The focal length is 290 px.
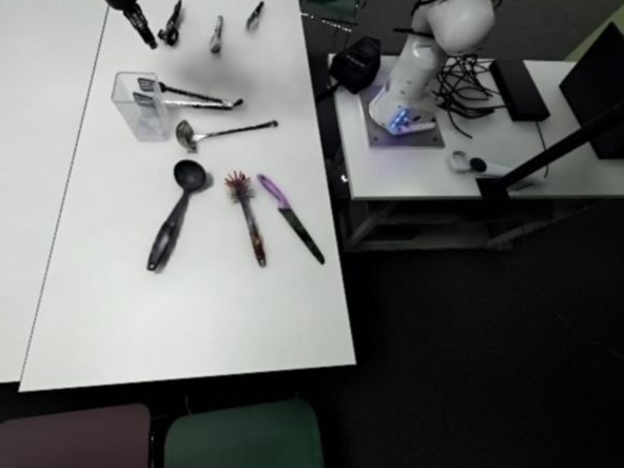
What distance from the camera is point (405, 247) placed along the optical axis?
5.390 feet

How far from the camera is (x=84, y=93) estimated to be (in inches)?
33.24

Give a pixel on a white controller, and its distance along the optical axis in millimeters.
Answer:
(491, 171), 991 millimeters

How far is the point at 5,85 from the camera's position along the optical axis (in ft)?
2.610

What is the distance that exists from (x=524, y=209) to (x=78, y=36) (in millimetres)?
1898

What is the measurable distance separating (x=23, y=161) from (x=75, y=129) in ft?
0.550

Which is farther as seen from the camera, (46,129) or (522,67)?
(522,67)

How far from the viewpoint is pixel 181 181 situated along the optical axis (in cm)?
79.5

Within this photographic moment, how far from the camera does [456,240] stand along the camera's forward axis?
5.643 feet

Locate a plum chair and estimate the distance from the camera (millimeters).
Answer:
(63,467), 727 millimeters

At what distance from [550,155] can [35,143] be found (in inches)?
55.12

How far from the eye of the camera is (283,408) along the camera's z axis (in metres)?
0.914

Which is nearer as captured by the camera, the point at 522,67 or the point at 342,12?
the point at 522,67

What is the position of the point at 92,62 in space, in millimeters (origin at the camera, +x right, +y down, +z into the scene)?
(-765, -592, 893)

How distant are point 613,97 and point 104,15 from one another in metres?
1.763

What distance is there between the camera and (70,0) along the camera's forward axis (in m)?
0.974

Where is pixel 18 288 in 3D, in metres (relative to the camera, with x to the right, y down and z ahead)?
(-0.715, 0.131, 0.615)

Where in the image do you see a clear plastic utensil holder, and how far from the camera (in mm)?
[151, 124], 768 mm

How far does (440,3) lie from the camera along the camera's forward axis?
628 millimetres
